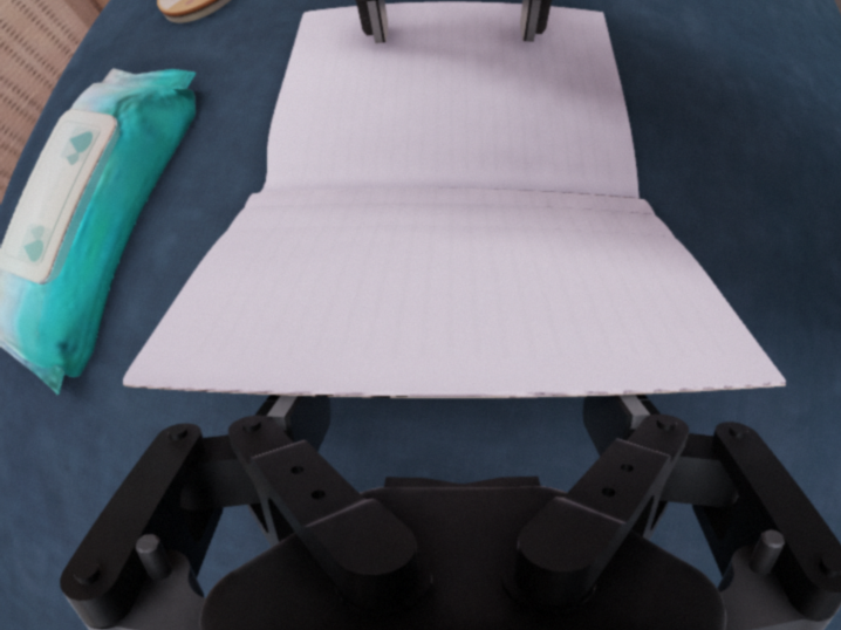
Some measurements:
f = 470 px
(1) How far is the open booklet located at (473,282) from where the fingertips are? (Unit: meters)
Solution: 0.036 m
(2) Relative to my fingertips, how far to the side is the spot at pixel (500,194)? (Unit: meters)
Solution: 0.023 m right
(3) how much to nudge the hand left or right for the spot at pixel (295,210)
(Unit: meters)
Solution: 0.077 m left
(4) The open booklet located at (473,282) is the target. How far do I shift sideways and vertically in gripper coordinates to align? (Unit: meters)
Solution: 0.006 m right, 0.031 m up
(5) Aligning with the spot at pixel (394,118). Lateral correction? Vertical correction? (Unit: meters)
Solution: 0.034 m left, 0.102 m up
